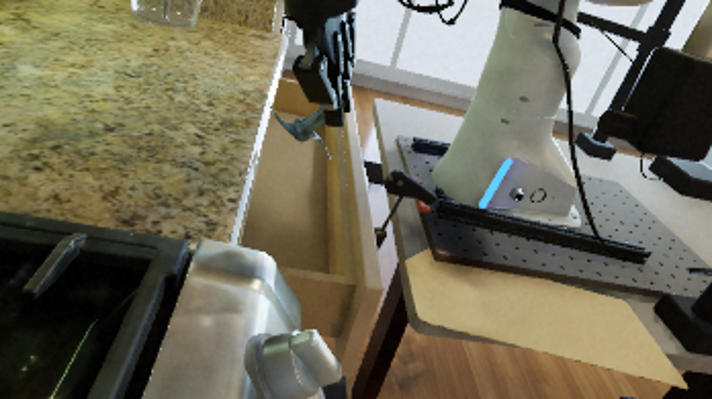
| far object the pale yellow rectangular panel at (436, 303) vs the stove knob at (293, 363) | the pale yellow rectangular panel |
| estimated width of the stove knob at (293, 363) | 4.1 cm |
